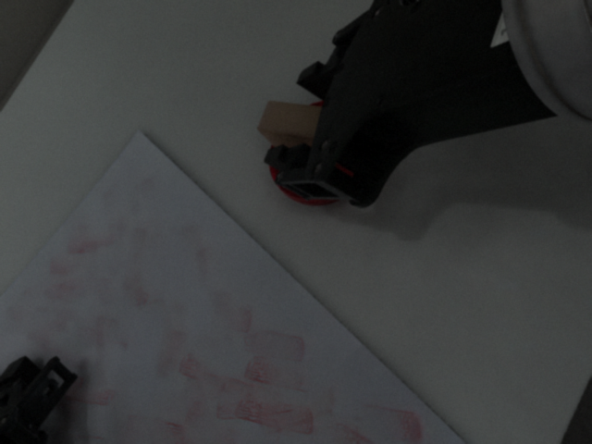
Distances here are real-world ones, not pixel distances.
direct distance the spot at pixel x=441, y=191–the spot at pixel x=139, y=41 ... 0.290 m.
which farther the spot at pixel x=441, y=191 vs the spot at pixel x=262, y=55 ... The spot at pixel x=262, y=55.
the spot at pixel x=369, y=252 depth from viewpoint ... 0.250 m.
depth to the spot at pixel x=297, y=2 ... 0.339 m.
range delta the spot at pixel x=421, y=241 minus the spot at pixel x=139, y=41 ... -0.162 m.
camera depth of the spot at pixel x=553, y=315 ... 0.205 m.
